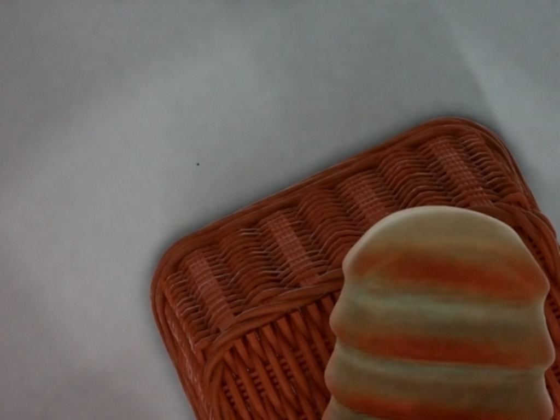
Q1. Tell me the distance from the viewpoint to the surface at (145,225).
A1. 13.1 inches

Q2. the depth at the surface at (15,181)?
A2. 13.0 inches

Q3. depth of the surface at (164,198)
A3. 13.1 inches

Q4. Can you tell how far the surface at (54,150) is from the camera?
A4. 13.0 inches

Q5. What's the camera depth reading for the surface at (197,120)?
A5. 13.0 inches

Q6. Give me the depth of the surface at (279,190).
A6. 13.1 inches

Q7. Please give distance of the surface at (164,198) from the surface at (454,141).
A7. 5.6 inches

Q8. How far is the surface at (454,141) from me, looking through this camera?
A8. 12.0 inches

